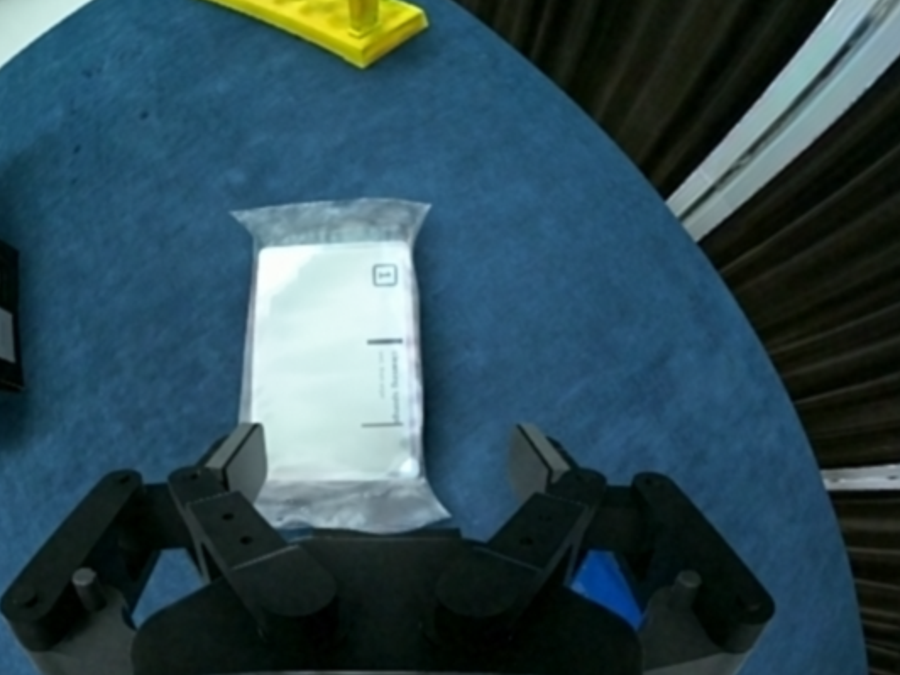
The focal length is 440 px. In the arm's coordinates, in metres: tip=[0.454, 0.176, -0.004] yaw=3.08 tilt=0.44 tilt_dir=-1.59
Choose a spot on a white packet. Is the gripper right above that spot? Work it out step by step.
White packet: at (344, 356)
Spot straight below the gripper: (388, 444)
Error right in the image ≈ -0.017 m
Error up in the image ≈ 0.035 m
Image right, in the arm's axes = (cos(yaw), sin(yaw)) = (cos(3.08), sin(3.08)) = (-0.998, 0.062)
Image up, in the arm's axes = (-sin(yaw), cos(yaw)) = (-0.062, -0.998)
Move = error right × image right + error up × image up = -0.017 × (-0.998, 0.062) + 0.035 × (-0.062, -0.998) = (0.015, -0.036) m
New position = tip + move = (0.454, 0.176) + (0.015, -0.036) = (0.469, 0.140) m
Distance to move = √(0.015² + (-0.036)²) = 0.039 m
Lined up (within 0.02 m)? 0.039 ≥ 0.02, so no
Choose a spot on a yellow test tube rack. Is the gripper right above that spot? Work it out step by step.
Yellow test tube rack: at (310, 4)
Spot straight below the gripper: (388, 444)
Error right in the image ≈ -0.062 m
Error up in the image ≈ 0.311 m
Image right, in the arm's axes = (cos(yaw), sin(yaw)) = (cos(3.08), sin(3.08)) = (-0.998, 0.062)
Image up, in the arm's axes = (-sin(yaw), cos(yaw)) = (-0.062, -0.998)
Move = error right × image right + error up × image up = -0.062 × (-0.998, 0.062) + 0.311 × (-0.062, -0.998) = (0.043, -0.314) m
New position = tip + move = (0.454, 0.176) + (0.043, -0.314) = (0.497, -0.138) m
Distance to move = √(0.043² + (-0.314)²) = 0.317 m
Lined up (within 0.02 m)? 0.317 ≥ 0.02, so no
